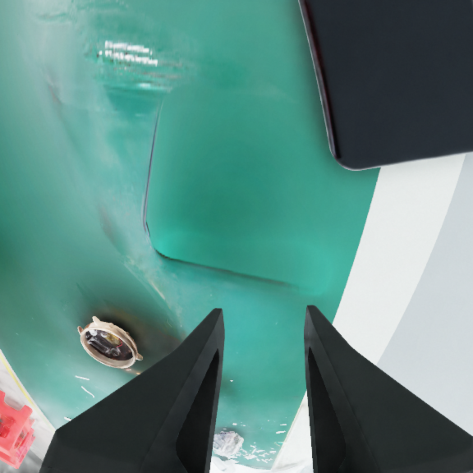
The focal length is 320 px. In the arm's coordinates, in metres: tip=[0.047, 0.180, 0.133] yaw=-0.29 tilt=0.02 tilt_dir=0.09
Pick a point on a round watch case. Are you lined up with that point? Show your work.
Round watch case: at (115, 349)
Where the gripper would land: (264, 240)
Gap right in the image ≈ -0.110 m
Gap up in the image ≈ -0.092 m
Image right, in the arm's axes = (cos(yaw), sin(yaw)) = (cos(-0.29), sin(-0.29)) = (0.958, -0.286)
Image up, in the arm's axes = (-sin(yaw), cos(yaw)) = (0.286, 0.958)
Move = gap right × image right + gap up × image up = -0.110 × (0.958, -0.286) + (-0.092) × (0.286, 0.958) = (-0.132, -0.057) m
Goal = tip + move = (0.047, 0.180) + (-0.132, -0.057) = (-0.085, 0.123) m
Length of the move = √((-0.132)² + (-0.057)²) = 0.144 m
Lined up (within 0.02 m)? 0.144 ≥ 0.02, so no
